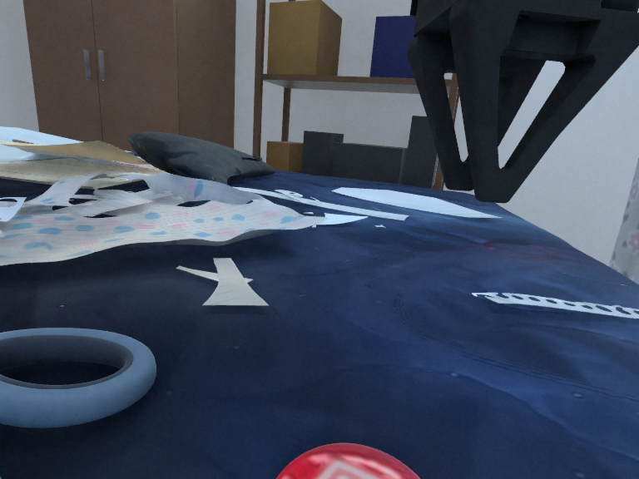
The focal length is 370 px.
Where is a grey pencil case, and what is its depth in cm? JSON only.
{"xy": [182, 155], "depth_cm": 49.7}
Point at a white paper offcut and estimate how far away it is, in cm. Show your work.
Location: (433, 204)
Opposite edges: (336, 188), (490, 214)
Apparent size = √((490 - 336)² + (214 - 188)²) = 156 px
Physical size ≈ 21.1 cm
Depth = focal length · physical size / apparent size = 370 · 21.1 / 156 = 50.0 cm
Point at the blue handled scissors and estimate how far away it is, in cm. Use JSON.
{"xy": [48, 412], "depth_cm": 9.2}
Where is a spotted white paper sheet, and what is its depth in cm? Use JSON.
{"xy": [195, 224], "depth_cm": 28.6}
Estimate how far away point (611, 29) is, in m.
0.130
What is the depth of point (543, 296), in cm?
21.9
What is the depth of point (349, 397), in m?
0.121
